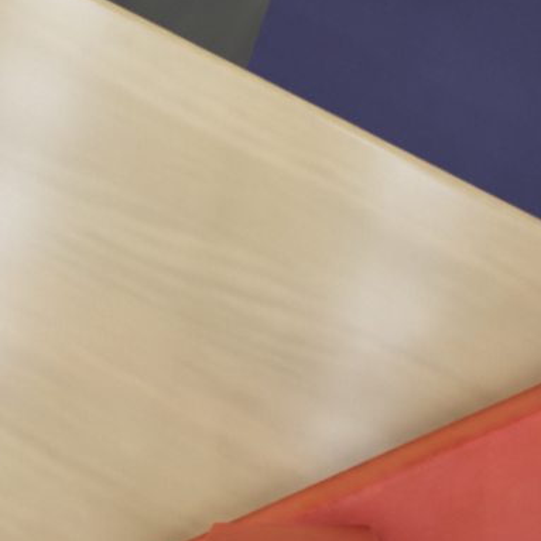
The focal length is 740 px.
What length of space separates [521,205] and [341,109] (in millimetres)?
92

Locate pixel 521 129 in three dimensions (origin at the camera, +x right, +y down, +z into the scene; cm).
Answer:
(11.3, -6.4, 33.3)

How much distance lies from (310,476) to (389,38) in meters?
0.216

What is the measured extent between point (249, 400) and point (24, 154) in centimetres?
9.8

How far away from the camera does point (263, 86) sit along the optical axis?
0.223 m

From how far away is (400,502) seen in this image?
0.170 meters

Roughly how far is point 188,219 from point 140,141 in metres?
0.027

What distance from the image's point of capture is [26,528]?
208 mm

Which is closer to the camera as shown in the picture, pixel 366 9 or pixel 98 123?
pixel 98 123

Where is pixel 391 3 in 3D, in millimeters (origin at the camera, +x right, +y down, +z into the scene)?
(56, -123, 344)

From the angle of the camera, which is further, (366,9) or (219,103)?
(366,9)

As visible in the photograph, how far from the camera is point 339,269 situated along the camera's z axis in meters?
0.215

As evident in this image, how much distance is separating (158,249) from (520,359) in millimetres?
109

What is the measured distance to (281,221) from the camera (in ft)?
0.712

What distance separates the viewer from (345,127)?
0.723 feet

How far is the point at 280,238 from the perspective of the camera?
21.7 centimetres

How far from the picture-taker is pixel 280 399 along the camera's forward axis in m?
0.211

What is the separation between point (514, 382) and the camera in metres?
0.209

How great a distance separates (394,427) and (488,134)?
0.175 meters

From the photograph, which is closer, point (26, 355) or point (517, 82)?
point (26, 355)

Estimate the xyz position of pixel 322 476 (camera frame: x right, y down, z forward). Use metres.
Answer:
(0.015, 0.058, 0.207)
